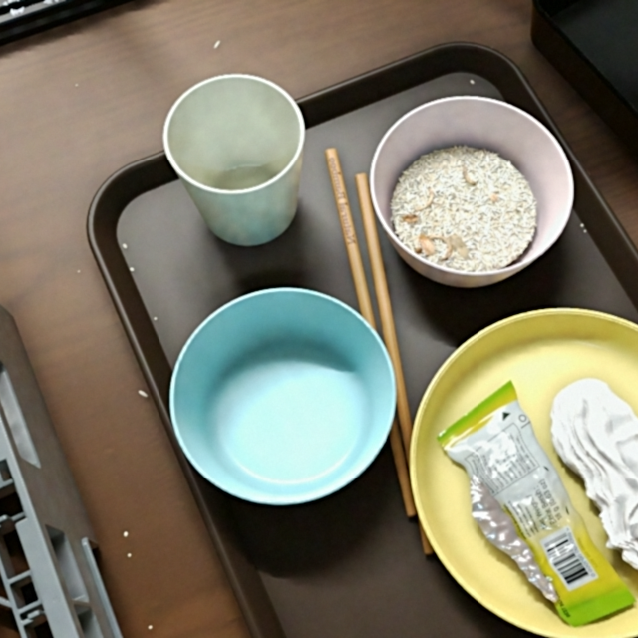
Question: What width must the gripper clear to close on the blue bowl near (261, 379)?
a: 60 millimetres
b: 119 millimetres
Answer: b

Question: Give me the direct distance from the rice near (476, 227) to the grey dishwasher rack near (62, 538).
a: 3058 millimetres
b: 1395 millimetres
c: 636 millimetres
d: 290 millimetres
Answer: d

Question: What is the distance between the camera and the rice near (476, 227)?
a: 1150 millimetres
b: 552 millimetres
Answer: b

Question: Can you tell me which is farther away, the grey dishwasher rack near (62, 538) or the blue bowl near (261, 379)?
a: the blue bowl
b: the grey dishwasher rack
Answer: a

